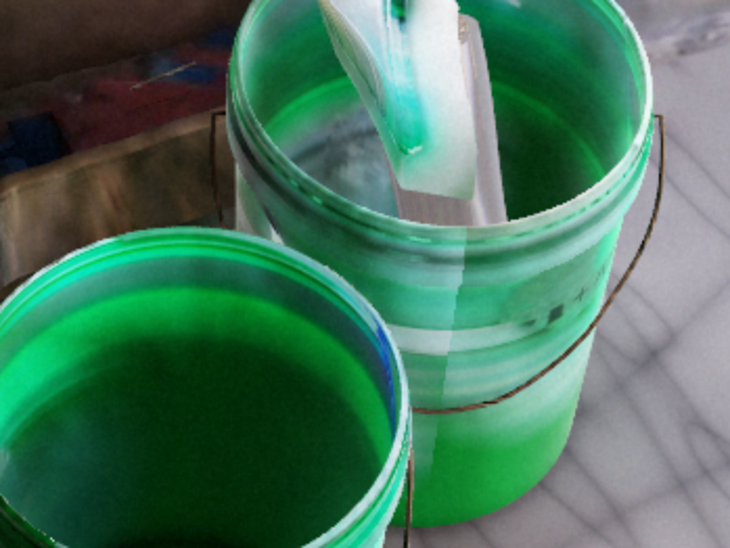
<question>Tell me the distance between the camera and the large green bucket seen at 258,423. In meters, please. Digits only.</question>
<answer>2.83</answer>
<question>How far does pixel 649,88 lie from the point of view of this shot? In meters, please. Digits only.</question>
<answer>2.81</answer>
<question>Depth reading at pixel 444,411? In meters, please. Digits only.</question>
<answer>2.86</answer>
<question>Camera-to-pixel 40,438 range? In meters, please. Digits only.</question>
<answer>2.79</answer>
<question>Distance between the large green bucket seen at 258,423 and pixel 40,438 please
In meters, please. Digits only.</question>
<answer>0.15</answer>
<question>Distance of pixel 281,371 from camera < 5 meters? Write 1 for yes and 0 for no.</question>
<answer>1</answer>
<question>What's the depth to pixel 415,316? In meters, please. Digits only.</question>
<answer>2.79</answer>
